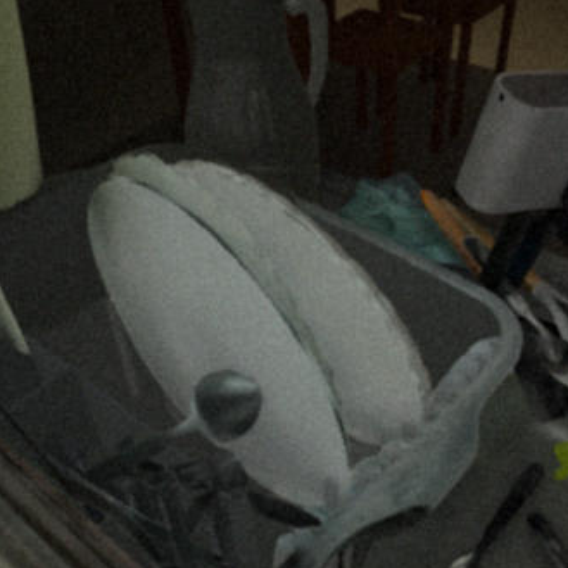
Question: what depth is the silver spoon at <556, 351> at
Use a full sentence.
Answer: The range from the camera to the silver spoon at <556, 351> is 21.6 in.

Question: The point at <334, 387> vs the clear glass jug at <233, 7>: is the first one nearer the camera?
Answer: Yes

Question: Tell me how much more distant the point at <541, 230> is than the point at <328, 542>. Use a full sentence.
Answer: The point at <541, 230> sits deeper in the scene than the point at <328, 542>, by 7.3 in.

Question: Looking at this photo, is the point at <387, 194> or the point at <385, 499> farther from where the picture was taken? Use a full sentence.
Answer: Of the point at <387, 194> and the point at <385, 499>, the one sitting further away is the point at <387, 194>.

